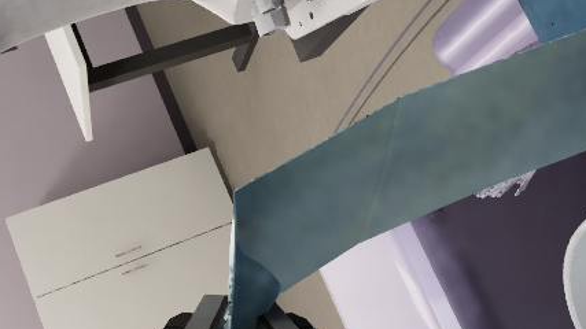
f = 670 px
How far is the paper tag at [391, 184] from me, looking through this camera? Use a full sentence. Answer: The paper tag at [391, 184] lies at roughly 20.7 cm from the camera.
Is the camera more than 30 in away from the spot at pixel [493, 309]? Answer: no
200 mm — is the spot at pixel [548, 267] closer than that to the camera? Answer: no
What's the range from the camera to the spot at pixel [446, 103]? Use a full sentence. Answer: Seen from the camera, the spot at pixel [446, 103] lies at a depth of 18.9 cm.
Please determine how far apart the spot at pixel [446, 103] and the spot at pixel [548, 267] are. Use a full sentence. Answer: From the spot at pixel [446, 103] to the spot at pixel [548, 267] it is 31.6 cm.
